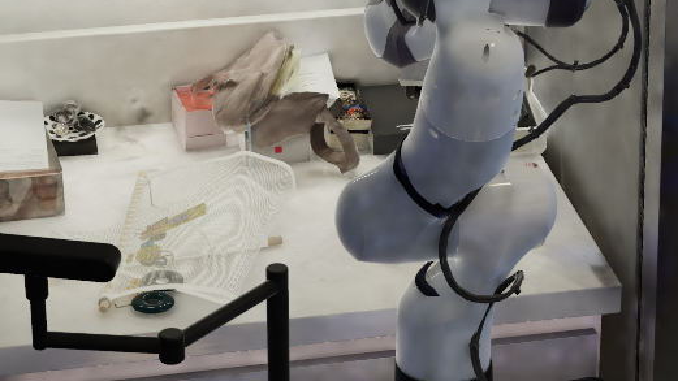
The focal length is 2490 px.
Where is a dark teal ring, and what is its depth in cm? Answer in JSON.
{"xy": [135, 301], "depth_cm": 320.1}
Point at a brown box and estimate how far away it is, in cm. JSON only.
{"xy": [20, 204], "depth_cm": 341.4}
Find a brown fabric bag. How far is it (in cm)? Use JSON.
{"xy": [272, 115], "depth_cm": 353.8}
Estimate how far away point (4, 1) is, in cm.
361.1
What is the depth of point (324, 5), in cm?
372.7
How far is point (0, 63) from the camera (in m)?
3.623
